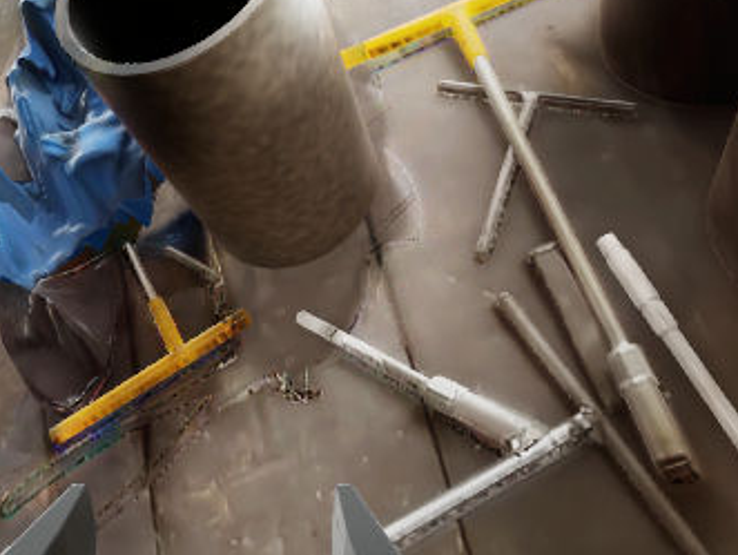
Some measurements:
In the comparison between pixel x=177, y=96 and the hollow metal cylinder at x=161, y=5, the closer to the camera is pixel x=177, y=96.
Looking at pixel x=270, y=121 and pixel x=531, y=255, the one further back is pixel x=531, y=255.
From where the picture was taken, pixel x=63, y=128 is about 387 millimetres away.
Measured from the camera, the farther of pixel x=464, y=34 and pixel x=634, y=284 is pixel x=464, y=34.
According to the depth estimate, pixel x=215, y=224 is 334 millimetres from the camera.
